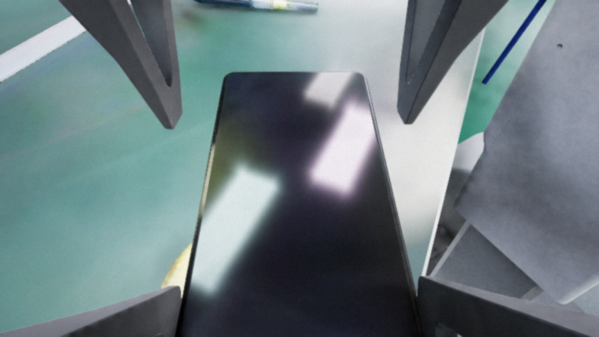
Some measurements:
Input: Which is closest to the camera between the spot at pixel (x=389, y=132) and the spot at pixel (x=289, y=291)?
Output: The spot at pixel (x=289, y=291).
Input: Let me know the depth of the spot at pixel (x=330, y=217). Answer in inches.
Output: 4.9 inches.
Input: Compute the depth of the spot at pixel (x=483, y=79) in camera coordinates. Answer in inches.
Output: 59.7 inches.
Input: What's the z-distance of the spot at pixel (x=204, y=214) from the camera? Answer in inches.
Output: 4.9 inches.
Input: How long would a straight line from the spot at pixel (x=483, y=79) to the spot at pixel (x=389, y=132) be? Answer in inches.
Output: 57.3 inches.
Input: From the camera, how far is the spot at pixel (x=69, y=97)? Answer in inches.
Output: 12.3 inches.
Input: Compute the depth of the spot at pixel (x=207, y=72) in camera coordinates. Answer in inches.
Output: 13.2 inches.
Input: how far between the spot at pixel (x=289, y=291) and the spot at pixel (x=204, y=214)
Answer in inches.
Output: 1.6 inches.
